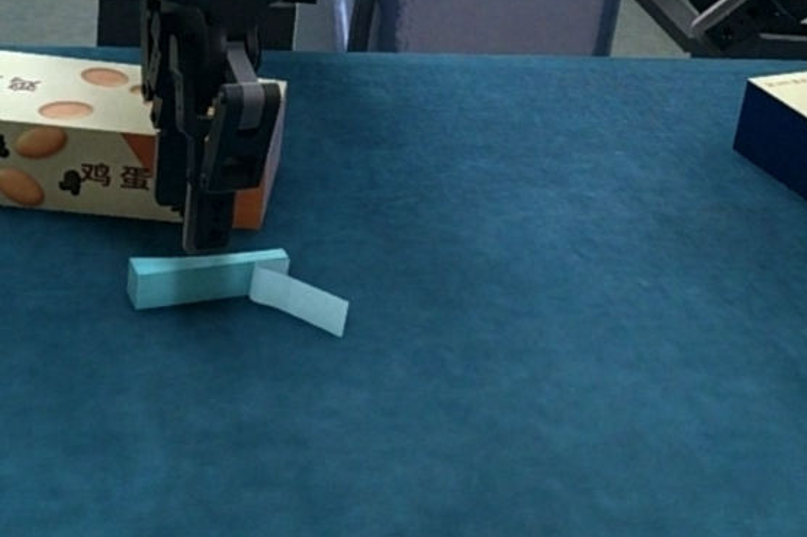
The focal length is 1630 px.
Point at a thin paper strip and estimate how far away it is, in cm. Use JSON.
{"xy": [293, 295], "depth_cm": 79.3}
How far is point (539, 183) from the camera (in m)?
0.968
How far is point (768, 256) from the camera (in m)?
0.923
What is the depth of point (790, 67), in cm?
120.4
